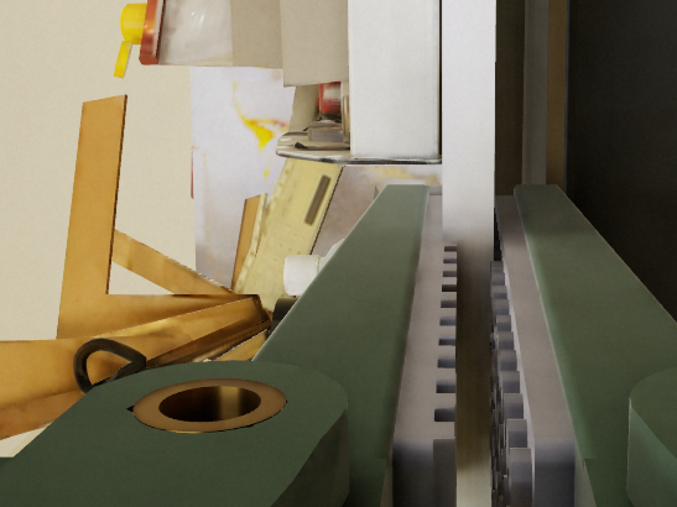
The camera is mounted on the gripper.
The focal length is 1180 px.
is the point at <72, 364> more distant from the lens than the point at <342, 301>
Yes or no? yes
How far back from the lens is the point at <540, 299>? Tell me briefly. The point at <540, 299> sits about 8.1 centimeters away.
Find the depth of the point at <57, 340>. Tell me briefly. Depth: 78.5 centimeters.
